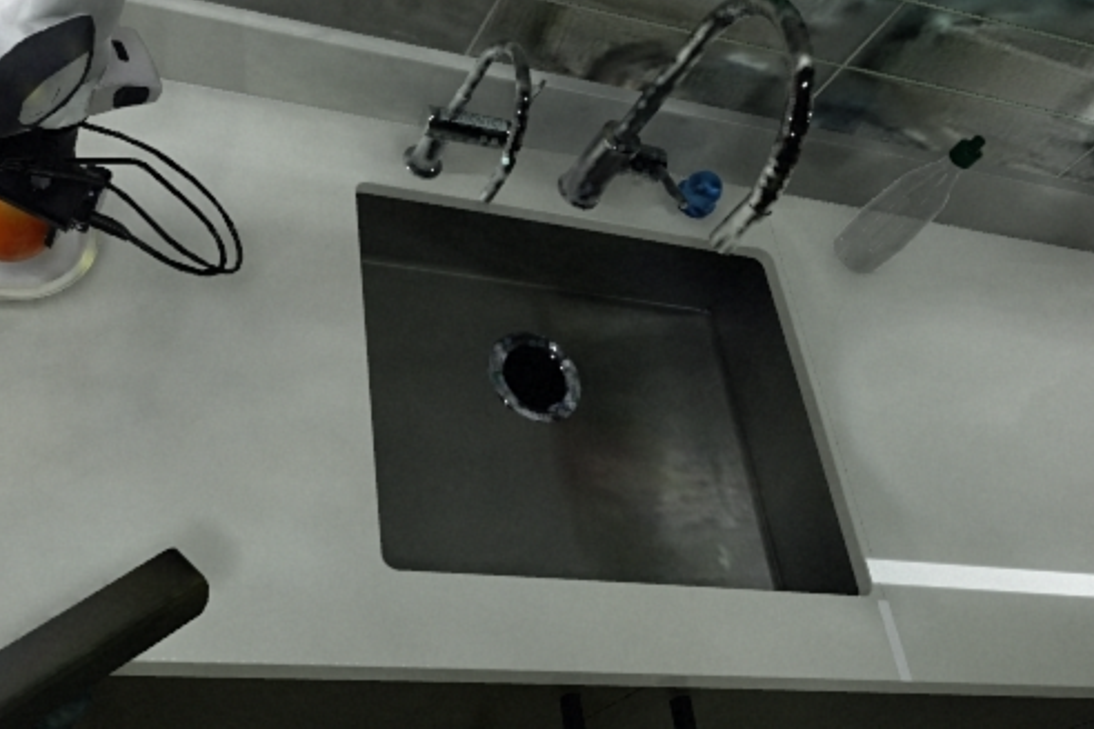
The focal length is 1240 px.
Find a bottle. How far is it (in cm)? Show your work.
Pixel: (894, 223)
Opposite edges: (844, 266), (975, 135)
Size in the image = sqrt((975 - 844)^2 + (266 - 135)^2) = 185 px
Physical size: about 21.8 cm
Distance = focal length * physical size / size in the image = 1240 * 21.8 / 185 = 146.1 cm
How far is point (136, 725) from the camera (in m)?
1.13
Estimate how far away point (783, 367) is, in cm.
139.6
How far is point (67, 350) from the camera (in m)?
1.05
